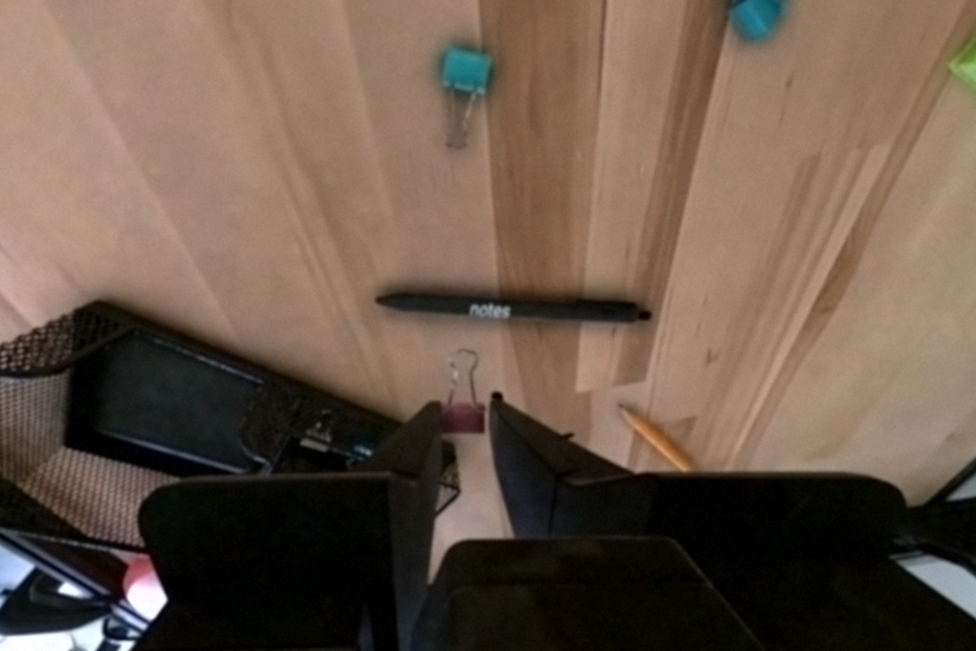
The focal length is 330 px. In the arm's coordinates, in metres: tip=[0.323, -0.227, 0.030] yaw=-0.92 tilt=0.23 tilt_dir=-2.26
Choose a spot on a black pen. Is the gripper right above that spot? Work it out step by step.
Black pen: pixel (542, 311)
Where the gripper would land: (444, 319)
Error right in the picture ≈ 0.047 m
Error up in the picture ≈ 0.008 m
Picture right, in the arm's axes = (cos(yaw), sin(yaw)) = (cos(-0.92), sin(-0.92)) = (0.606, -0.796)
Picture up, in the arm's axes = (-sin(yaw), cos(yaw)) = (0.796, 0.606)
Move = error right × picture right + error up × picture up = 0.047 × (0.606, -0.796) + 0.008 × (0.796, 0.606) = (0.035, -0.033) m
New position = tip + move = (0.323, -0.227) + (0.035, -0.033) = (0.358, -0.260) m
Length of the move = √(0.035² + (-0.033)²) = 0.048 m
Lined up (within 0.02 m)? 0.048 ≥ 0.02, so no
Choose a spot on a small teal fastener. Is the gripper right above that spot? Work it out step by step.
Small teal fastener: pixel (455, 65)
Where the gripper would land: (444, 319)
Error right in the picture ≈ 0.000 m
Error up in the picture ≈ 0.098 m
Picture right, in the arm's axes = (cos(yaw), sin(yaw)) = (cos(-0.92), sin(-0.92)) = (0.606, -0.796)
Picture up, in the arm's axes = (-sin(yaw), cos(yaw)) = (0.796, 0.606)
Move = error right × picture right + error up × picture up = 0.000 × (0.606, -0.796) + 0.098 × (0.796, 0.606) = (0.078, 0.059) m
New position = tip + move = (0.323, -0.227) + (0.078, 0.059) = (0.401, -0.168) m
Length of the move = √(0.078² + 0.059²) = 0.098 m
Lined up (within 0.02 m)? 0.098 ≥ 0.02, so no
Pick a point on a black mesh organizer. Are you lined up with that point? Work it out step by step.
Black mesh organizer: pixel (250, 414)
Where the gripper would land: (444, 319)
Error right in the picture ≈ -0.090 m
Error up in the picture ≈ -0.029 m
Picture right, in the arm's axes = (cos(yaw), sin(yaw)) = (cos(-0.92), sin(-0.92)) = (0.606, -0.796)
Picture up, in the arm's axes = (-sin(yaw), cos(yaw)) = (0.796, 0.606)
Move = error right × picture right + error up × picture up = -0.090 × (0.606, -0.796) + (-0.029) × (0.796, 0.606) = (-0.078, 0.054) m
New position = tip + move = (0.323, -0.227) + (-0.078, 0.054) = (0.245, -0.173) m
Length of the move = √((-0.078)² + 0.054²) = 0.095 m
Lined up (within 0.02 m)? 0.095 ≥ 0.02, so no
